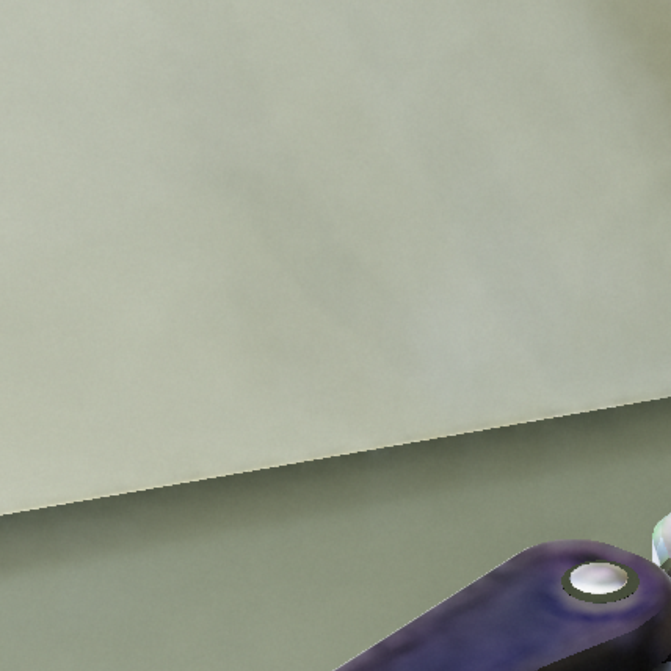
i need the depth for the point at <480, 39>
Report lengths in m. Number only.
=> 0.139
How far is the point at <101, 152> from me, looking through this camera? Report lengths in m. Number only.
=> 0.138
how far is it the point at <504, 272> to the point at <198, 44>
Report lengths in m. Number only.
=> 0.035
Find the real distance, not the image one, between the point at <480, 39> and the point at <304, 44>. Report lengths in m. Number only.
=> 0.015
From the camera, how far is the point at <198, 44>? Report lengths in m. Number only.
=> 0.135
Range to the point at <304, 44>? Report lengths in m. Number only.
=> 0.137
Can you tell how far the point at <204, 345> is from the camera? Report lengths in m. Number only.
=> 0.146
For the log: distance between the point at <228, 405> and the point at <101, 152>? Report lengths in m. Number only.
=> 0.026
